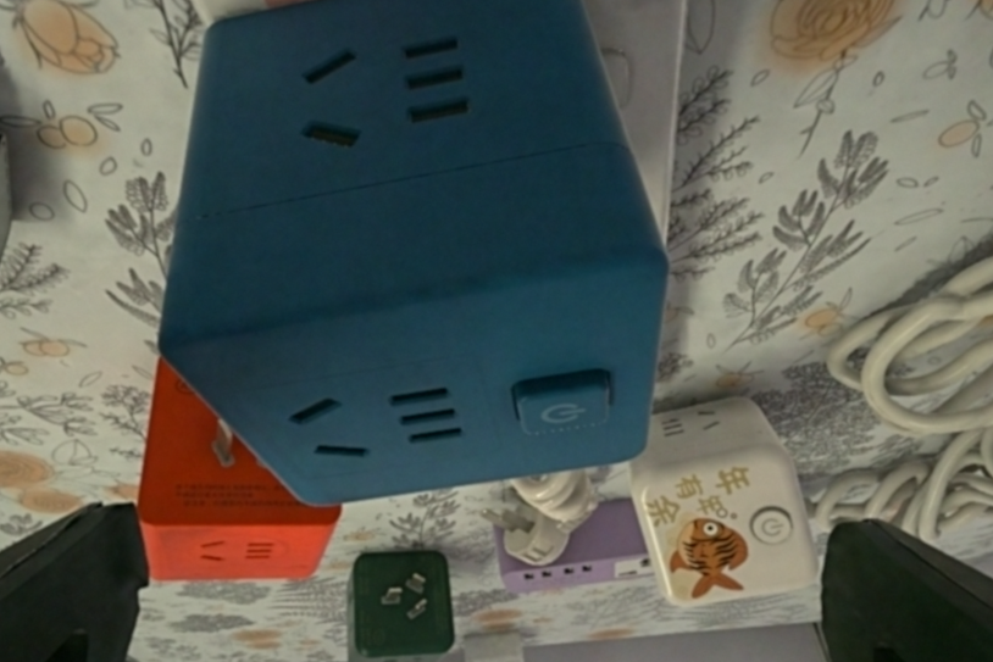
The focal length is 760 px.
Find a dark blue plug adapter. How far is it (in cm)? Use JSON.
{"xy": [458, 302], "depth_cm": 8.3}
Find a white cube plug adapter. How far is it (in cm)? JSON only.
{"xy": [711, 479], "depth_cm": 26.9}
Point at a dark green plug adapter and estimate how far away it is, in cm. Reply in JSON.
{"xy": [411, 600], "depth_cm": 43.3}
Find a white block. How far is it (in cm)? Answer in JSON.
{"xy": [505, 643], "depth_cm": 65.6}
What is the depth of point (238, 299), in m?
0.09
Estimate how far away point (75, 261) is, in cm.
21.1
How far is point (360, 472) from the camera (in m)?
0.12
